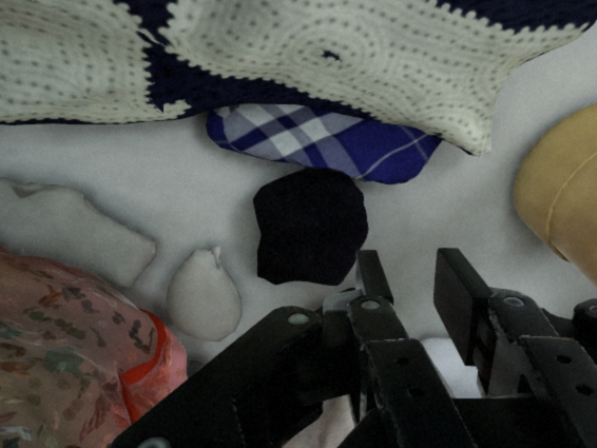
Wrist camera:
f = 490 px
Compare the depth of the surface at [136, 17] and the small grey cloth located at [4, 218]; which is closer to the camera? surface at [136, 17]
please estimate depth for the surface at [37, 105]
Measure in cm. 19.7
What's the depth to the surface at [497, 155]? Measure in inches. 11.8
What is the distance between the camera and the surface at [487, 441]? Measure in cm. 8.2
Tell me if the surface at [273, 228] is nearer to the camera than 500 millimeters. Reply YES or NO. YES
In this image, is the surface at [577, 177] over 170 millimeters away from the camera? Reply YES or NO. YES
